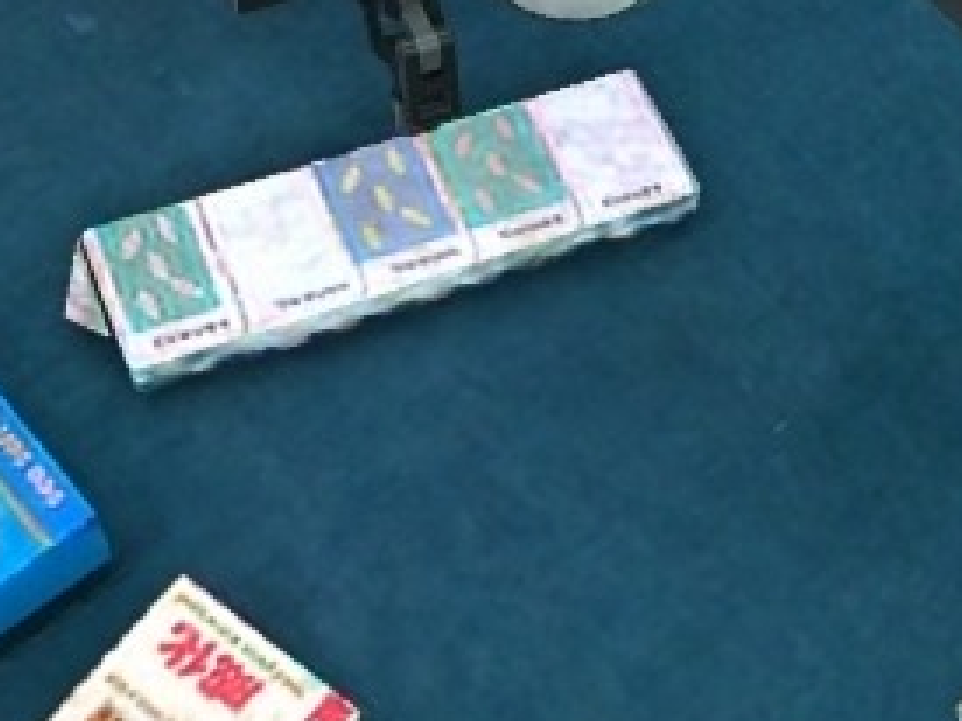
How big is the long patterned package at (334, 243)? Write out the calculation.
True span ≈ 28.8 cm
Edges: (108, 312), (674, 140)
Span in pixels = √((674 - 108)² + (312 - 140)²) = 592 px
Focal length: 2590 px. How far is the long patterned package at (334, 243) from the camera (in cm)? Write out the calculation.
Distance from the camera = focal length × true span / span in pixels = 2590 × 28.8 / 592 = 126.0 cm
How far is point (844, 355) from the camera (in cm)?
128.5
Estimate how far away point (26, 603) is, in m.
1.17
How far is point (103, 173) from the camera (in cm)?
130.7
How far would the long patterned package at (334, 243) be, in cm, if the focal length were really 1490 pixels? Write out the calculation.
Distance from the camera = focal length × true span / span in pixels = 1490 × 28.8 / 592 = 72.5 cm
